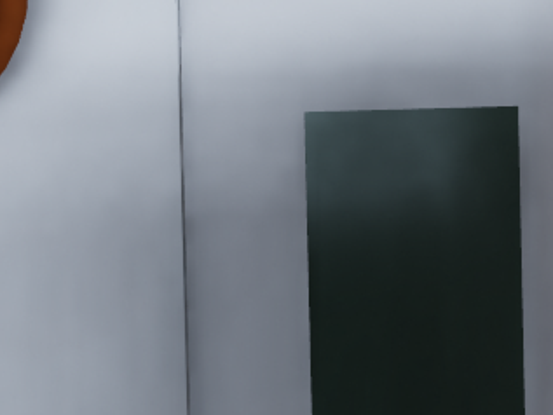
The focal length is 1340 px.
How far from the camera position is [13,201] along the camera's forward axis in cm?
8.8

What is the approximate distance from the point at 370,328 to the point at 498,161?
1.4 centimetres

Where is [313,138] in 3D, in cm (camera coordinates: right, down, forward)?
(0.2, -0.5, 8.9)

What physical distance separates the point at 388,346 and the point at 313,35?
0.021m

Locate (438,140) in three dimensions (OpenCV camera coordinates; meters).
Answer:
(0.011, -0.004, 0.089)

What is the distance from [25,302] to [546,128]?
1.43 inches

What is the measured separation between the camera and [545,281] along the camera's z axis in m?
0.090

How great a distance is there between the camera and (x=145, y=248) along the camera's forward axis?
0.088m

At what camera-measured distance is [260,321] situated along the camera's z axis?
8.9 centimetres

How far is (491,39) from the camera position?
8.9 centimetres

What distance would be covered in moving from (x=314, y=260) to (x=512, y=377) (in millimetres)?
15

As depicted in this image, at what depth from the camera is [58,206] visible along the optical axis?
8.8 cm

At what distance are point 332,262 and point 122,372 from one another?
0.016m

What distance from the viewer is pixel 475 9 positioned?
0.089 meters

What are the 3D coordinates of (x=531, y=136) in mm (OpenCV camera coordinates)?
(17, -5, 90)

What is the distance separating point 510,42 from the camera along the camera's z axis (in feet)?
0.293

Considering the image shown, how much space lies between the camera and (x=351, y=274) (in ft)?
0.291

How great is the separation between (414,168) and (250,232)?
0.038ft
